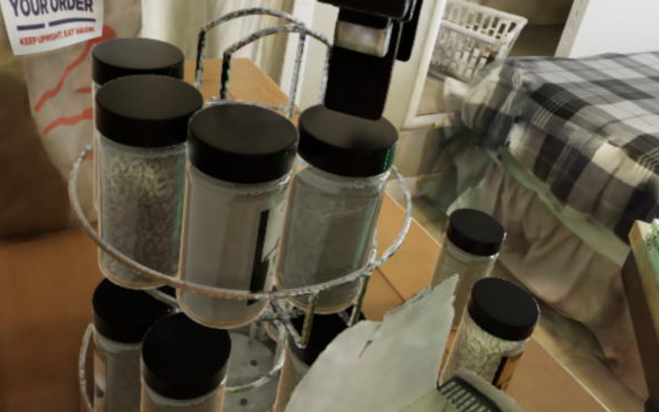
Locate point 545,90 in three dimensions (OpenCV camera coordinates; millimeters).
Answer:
(647, -359, 1699)

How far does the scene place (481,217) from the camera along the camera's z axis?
46.8 cm

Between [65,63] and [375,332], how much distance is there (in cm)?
30.4

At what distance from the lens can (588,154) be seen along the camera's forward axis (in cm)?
156.5

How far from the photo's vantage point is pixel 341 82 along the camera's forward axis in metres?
0.198

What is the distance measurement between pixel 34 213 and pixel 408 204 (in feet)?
1.058

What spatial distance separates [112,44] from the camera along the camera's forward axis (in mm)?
275

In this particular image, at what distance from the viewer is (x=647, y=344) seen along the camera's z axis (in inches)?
30.73

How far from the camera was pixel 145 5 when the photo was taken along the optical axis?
1.172 meters

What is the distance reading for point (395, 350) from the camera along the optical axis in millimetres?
281

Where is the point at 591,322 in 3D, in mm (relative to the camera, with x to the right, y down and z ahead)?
(793, 331, 1843)

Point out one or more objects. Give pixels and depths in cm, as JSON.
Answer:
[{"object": "silver spice rack", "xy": [240, 408], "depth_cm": 39.2}]

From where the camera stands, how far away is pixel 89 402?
33.6cm

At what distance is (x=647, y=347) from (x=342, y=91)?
2.408 feet
